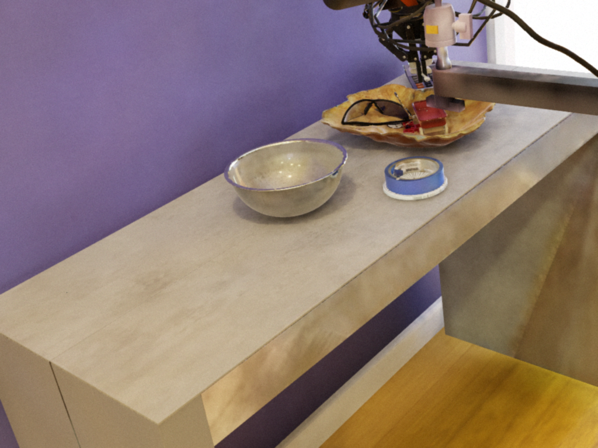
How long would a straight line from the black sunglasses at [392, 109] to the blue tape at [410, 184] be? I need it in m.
0.32 m.

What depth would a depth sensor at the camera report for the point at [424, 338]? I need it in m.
2.24 m.

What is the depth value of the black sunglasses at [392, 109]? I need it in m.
1.60 m.

